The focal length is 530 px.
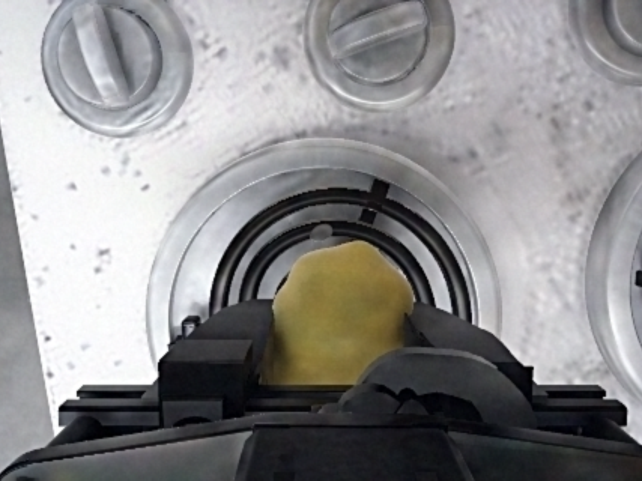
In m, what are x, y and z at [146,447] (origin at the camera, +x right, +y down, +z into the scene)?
(-0.024, 0.029, 0.074)

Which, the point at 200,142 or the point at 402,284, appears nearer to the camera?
the point at 402,284

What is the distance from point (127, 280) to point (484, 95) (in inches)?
5.97

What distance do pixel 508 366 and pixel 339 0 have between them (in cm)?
14.0

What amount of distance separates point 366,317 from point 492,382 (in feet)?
0.119

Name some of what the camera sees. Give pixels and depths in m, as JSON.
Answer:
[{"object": "hob knob", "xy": [109, 41], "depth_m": 0.177}]

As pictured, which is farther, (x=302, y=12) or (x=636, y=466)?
(x=302, y=12)

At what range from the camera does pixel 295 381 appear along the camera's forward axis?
0.379 feet

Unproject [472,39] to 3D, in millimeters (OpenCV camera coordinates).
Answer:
(55, -73, 191)

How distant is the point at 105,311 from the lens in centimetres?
20.5

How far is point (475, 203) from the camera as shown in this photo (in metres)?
0.199

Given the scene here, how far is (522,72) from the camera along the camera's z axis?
7.58 inches

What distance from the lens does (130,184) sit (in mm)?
199

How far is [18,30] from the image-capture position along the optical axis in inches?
7.57

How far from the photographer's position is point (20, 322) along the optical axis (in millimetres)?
832

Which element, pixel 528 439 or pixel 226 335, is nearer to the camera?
pixel 528 439

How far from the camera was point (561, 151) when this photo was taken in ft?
0.643

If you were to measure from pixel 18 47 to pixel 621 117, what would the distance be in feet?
0.731
